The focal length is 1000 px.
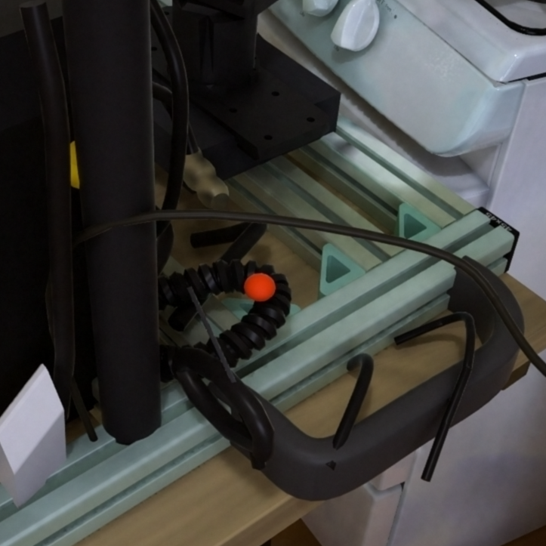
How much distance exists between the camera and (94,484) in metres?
0.534

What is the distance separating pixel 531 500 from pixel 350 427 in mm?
1002

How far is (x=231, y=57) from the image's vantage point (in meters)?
0.724

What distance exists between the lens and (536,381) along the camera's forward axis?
4.005 ft

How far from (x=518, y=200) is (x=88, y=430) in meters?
0.549

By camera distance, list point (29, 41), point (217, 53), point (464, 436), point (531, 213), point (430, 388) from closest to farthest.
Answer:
point (29, 41) < point (430, 388) < point (217, 53) < point (531, 213) < point (464, 436)

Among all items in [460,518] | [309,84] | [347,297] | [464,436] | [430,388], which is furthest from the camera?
[460,518]

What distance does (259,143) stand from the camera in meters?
0.700

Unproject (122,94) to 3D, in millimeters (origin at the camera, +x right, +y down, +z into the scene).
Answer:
(-60, -72, 404)

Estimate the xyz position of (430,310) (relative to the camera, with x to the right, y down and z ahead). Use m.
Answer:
(0.108, 0.025, 0.683)

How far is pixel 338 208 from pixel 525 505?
91.2cm

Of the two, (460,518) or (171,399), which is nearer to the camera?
(171,399)

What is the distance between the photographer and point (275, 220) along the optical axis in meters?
0.452

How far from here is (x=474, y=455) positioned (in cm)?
127.4

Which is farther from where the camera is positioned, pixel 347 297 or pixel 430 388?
pixel 347 297

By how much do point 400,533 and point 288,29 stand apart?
67.4 centimetres

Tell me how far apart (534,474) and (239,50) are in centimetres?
91.0

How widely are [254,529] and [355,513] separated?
2.481 ft

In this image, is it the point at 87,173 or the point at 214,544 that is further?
the point at 214,544

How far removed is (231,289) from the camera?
0.606 metres

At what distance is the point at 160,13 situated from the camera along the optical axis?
47.3 centimetres

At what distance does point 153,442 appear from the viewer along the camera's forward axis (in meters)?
0.557

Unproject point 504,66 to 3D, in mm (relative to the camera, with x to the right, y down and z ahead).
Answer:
(194, -172, 836)
